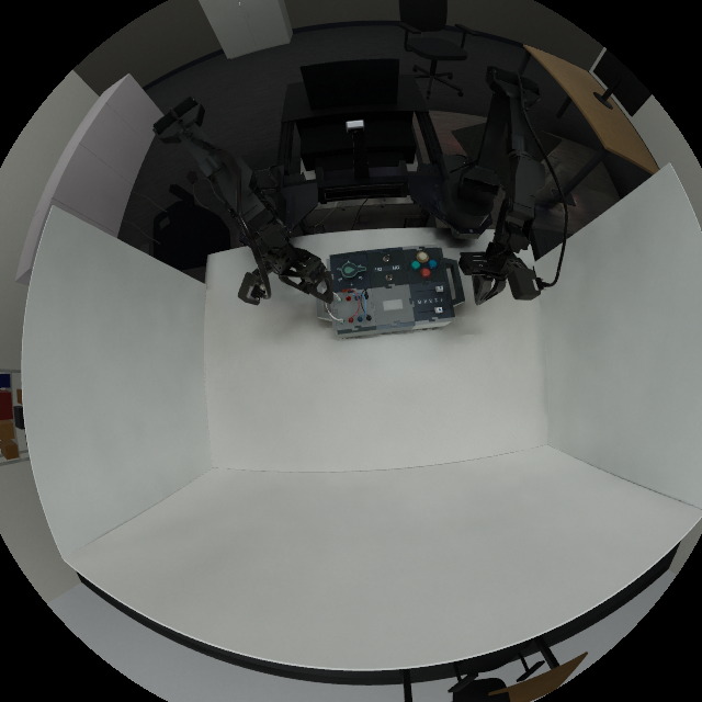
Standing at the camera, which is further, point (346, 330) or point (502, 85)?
point (346, 330)

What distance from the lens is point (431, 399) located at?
0.745 meters

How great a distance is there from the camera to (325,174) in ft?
2.430

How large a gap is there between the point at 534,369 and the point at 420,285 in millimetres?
460

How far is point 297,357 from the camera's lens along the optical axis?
78.3 centimetres

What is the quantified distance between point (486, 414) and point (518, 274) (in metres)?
0.496

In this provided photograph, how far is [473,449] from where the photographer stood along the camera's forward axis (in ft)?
2.375

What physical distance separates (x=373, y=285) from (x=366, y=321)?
9.8 cm

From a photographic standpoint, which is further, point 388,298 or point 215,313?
point 215,313

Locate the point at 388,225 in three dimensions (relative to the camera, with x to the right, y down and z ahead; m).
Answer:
(0.153, -0.509, 1.020)

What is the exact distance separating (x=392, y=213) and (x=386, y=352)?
0.548m

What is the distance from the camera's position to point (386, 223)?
1.002m

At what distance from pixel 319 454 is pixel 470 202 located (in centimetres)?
82.0

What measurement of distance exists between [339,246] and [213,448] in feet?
2.518

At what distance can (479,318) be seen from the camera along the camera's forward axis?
751 millimetres

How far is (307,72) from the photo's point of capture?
548 millimetres

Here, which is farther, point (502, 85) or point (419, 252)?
point (419, 252)

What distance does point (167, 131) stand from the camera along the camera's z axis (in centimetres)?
30.0

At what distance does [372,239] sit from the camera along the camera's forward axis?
2.600ft

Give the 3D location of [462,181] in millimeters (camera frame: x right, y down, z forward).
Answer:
(272, -414, 540)

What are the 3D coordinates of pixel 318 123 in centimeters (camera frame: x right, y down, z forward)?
(-12.5, -88.2, 79.5)
